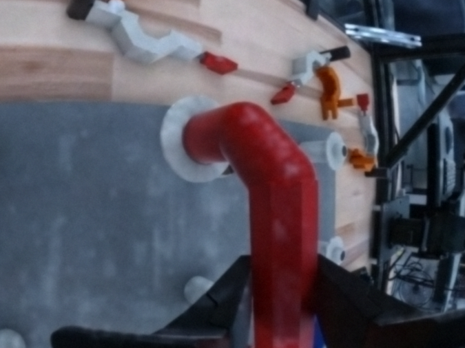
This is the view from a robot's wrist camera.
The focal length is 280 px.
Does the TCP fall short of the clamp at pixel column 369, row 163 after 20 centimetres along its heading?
yes
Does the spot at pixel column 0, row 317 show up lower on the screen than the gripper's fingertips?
yes
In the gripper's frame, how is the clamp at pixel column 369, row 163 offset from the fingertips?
right: 16.7 centimetres / down: 1.6 centimetres / forward: 29.8 centimetres
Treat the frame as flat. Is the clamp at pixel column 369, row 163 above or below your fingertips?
above
